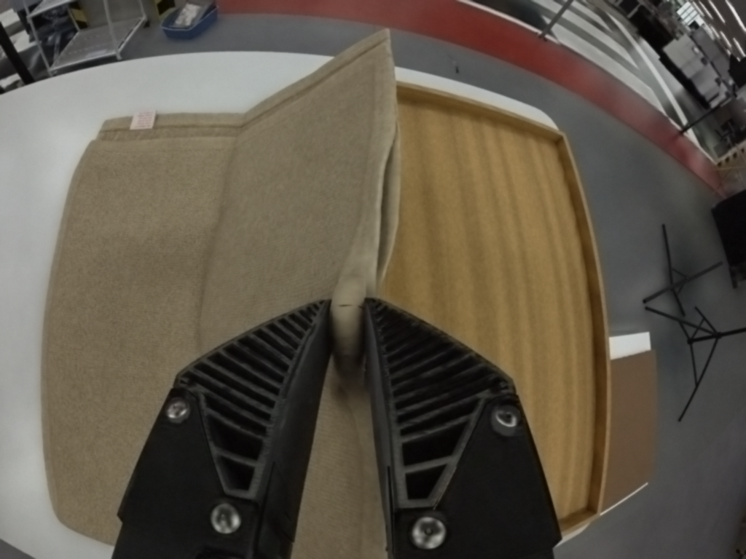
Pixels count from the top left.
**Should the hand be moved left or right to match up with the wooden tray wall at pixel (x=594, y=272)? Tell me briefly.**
For the wooden tray wall at pixel (x=594, y=272), it's right.

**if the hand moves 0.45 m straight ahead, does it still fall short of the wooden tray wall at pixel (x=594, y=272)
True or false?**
false

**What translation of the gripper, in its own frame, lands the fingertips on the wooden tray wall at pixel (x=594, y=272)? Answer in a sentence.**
Shift 0.255 m to the right, 0.089 m down and 0.184 m forward.

